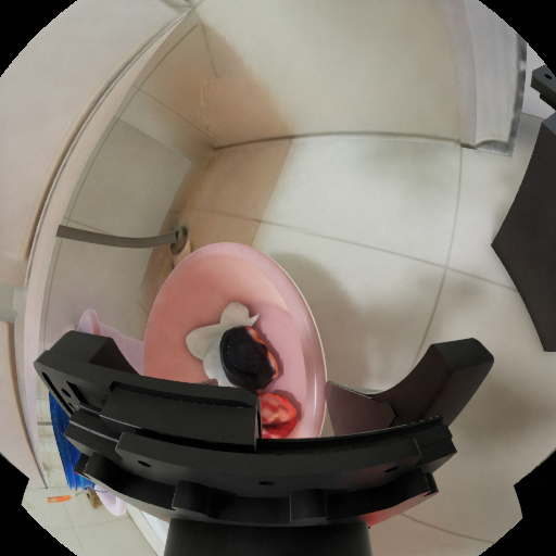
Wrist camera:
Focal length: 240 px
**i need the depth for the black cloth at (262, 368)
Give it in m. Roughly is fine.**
about 0.29 meters

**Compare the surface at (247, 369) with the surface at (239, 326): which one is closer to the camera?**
the surface at (247, 369)

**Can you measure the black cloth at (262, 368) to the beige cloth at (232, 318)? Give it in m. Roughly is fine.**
about 0.09 meters

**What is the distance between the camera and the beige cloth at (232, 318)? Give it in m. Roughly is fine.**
about 0.35 meters

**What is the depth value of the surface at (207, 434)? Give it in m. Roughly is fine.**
about 0.03 meters

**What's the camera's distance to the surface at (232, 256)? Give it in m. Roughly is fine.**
about 0.26 meters

